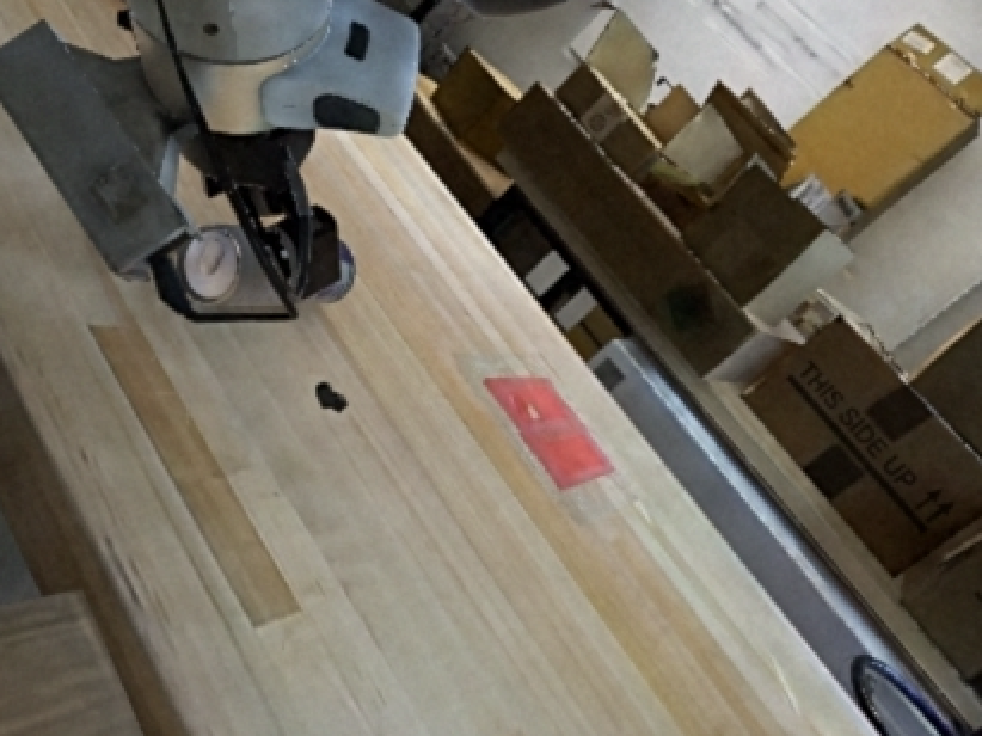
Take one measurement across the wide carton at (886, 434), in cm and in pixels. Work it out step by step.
Actual span ≈ 25.0 cm
Opposite edges: (819, 492), (924, 403)
Apparent span = √((924 - 819)² + (492 - 403)²) = 138 px
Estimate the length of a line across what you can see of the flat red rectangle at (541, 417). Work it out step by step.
Actual span ≈ 19.4 cm
Opposite edges: (493, 353), (611, 510)
Apparent span = √((611 - 493)² + (510 - 353)²) = 196 px
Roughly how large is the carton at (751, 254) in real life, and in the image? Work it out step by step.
Actual span ≈ 20.2 cm
Opposite edges: (721, 284), (804, 203)
Apparent span = √((804 - 721)² + (284 - 203)²) = 116 px
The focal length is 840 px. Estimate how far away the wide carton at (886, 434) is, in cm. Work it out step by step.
Depth = focal length × actual span / apparent span = 840 × 25.0 / 138 = 152.2 cm
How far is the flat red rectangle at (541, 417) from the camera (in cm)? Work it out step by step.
Depth = focal length × actual span / apparent span = 840 × 19.4 / 196 = 83.1 cm
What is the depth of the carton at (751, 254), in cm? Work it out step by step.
Depth = focal length × actual span / apparent span = 840 × 20.2 / 116 = 146.3 cm
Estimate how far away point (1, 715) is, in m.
0.296
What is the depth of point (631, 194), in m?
1.632
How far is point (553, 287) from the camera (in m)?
2.430
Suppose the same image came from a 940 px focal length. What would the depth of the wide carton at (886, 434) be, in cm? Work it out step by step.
Depth = focal length × actual span / apparent span = 940 × 25.0 / 138 = 170.3 cm
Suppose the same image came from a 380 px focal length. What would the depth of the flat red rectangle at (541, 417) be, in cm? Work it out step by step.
Depth = focal length × actual span / apparent span = 380 × 19.4 / 196 = 37.6 cm
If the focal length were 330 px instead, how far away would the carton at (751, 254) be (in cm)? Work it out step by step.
Depth = focal length × actual span / apparent span = 330 × 20.2 / 116 = 57.5 cm
